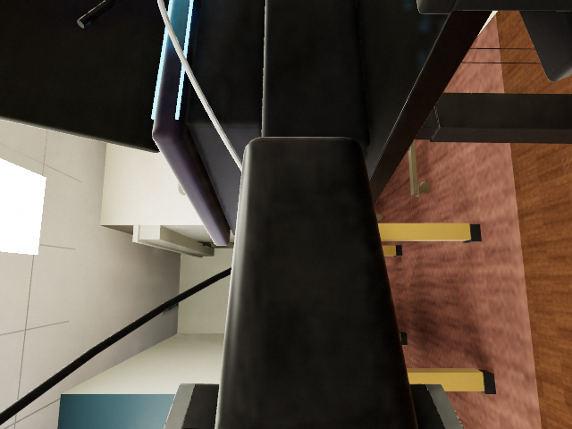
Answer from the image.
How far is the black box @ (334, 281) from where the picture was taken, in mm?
I'd estimate 108 mm.
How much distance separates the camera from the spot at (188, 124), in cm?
About 30.6 cm from the camera.
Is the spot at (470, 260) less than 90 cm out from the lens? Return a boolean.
false
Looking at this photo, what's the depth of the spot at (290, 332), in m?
Roughly 0.098 m.
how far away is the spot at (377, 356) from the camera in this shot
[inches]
Its depth is about 3.7 in.
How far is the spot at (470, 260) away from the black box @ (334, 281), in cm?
The distance is about 183.5 cm.
